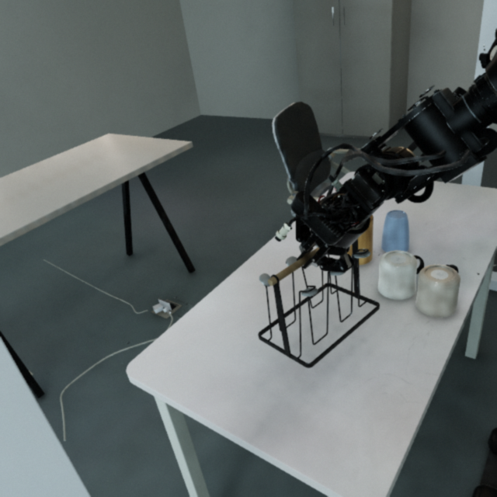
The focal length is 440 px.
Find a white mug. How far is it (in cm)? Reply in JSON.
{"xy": [438, 295], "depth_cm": 98.6}
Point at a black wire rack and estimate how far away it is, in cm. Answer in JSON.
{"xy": [281, 316], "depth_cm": 81.6}
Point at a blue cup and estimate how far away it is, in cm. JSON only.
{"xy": [392, 222], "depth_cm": 121.4}
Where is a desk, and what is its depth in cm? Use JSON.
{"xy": [116, 154], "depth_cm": 233.9}
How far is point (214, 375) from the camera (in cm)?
95.8
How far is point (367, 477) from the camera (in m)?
0.725
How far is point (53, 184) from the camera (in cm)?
206.9
